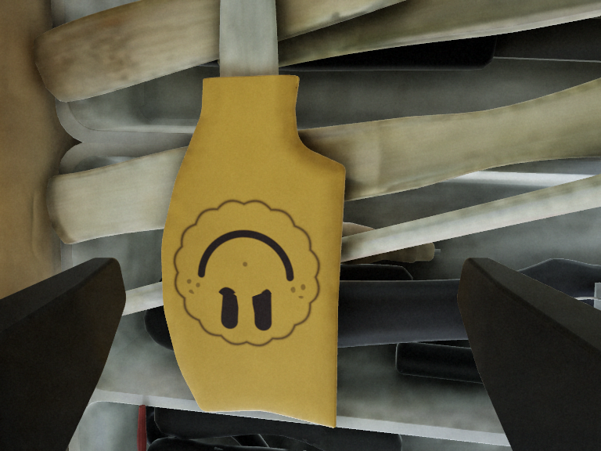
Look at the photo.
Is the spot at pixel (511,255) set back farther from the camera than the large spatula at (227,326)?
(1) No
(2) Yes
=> 2
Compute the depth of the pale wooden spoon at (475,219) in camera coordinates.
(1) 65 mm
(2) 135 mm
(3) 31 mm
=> 2
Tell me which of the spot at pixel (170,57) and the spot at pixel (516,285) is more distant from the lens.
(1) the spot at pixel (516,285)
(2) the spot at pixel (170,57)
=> 2
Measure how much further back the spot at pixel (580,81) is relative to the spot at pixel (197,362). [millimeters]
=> 26 mm.
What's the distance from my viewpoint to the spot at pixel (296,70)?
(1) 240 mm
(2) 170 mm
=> 2
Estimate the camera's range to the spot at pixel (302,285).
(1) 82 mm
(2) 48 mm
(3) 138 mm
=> 3
